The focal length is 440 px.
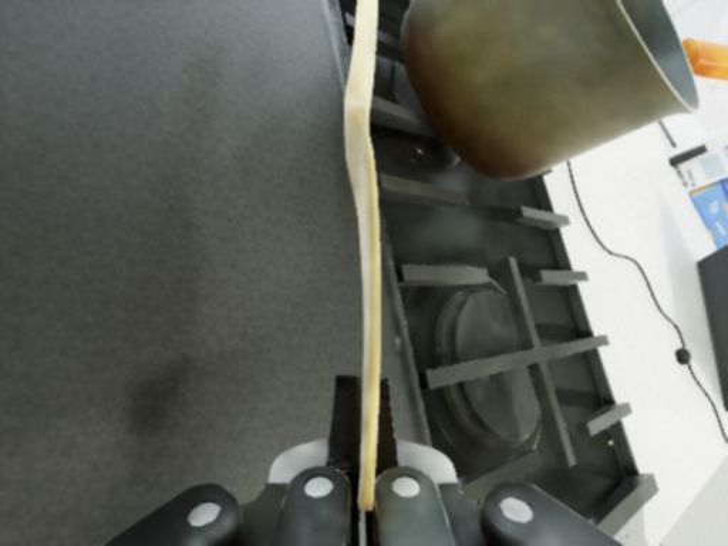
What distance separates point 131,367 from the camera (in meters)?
0.151

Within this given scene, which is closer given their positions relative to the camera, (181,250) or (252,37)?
(181,250)

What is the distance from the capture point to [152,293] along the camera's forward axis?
163mm

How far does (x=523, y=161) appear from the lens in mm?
310

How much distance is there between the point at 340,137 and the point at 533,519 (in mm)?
223

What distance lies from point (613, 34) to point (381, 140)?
17.6 cm

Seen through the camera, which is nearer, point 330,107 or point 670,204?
point 330,107

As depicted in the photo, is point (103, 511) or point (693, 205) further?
point (693, 205)

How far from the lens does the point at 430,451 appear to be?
0.097m

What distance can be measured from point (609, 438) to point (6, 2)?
0.487 meters

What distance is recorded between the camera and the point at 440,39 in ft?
0.919

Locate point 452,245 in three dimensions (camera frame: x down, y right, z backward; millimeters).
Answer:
(-24, 77, -378)

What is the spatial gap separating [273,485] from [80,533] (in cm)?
8.5

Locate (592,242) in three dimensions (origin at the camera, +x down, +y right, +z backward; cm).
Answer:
(-3.7, 27.5, -52.8)

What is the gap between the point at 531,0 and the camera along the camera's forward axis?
0.775ft

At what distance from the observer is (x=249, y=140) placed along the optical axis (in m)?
0.213

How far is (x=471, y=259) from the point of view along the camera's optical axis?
389 mm
